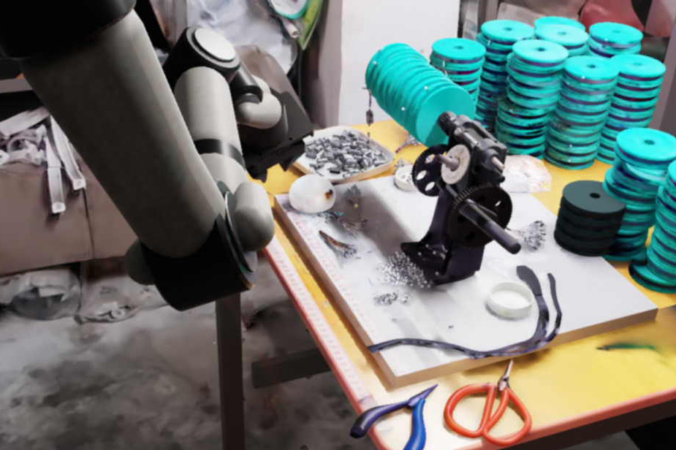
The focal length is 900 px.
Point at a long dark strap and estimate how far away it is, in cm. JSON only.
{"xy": [543, 312], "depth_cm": 101.7}
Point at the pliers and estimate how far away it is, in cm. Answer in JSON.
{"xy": [362, 424], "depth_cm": 87.5}
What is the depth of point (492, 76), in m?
1.352
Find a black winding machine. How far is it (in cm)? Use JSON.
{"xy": [470, 217], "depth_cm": 95.7}
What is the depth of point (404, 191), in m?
1.229
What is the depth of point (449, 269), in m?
1.051
